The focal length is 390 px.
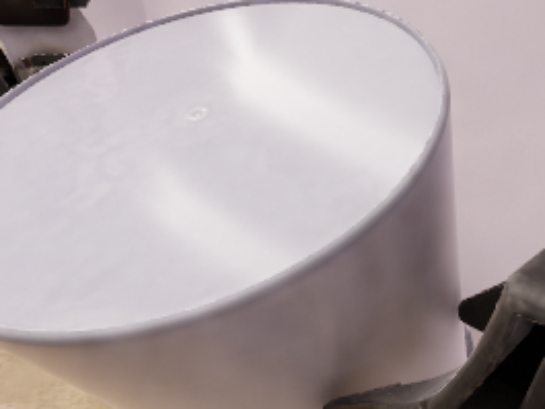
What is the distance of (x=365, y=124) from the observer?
0.441ft

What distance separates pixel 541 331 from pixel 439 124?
0.08 metres

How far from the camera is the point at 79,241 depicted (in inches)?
5.42

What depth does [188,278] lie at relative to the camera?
0.11 m

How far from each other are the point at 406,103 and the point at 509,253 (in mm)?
269

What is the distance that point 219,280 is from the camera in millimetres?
106

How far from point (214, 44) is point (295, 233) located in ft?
0.44

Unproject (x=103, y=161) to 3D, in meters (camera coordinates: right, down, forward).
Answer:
(-0.051, -0.011, 0.167)

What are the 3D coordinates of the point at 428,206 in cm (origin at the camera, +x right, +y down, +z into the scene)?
(5.3, 0.2, 11.7)

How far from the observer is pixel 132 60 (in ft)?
0.73

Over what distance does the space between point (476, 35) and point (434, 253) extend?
26.4 cm

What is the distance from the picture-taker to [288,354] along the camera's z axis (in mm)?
114

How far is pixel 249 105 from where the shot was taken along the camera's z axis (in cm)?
16.6

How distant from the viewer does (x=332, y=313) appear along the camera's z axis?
0.358 feet
